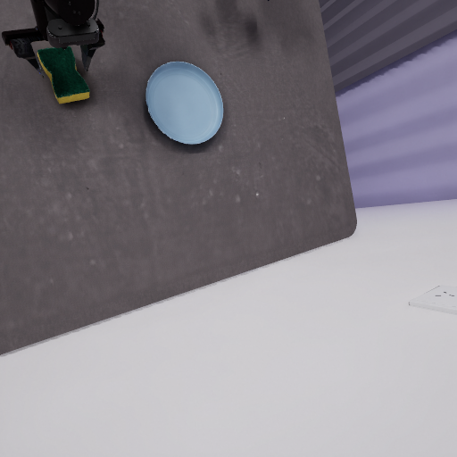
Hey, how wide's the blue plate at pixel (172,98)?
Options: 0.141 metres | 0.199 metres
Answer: 0.199 metres
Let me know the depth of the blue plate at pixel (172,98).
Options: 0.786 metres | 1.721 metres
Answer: 0.786 metres
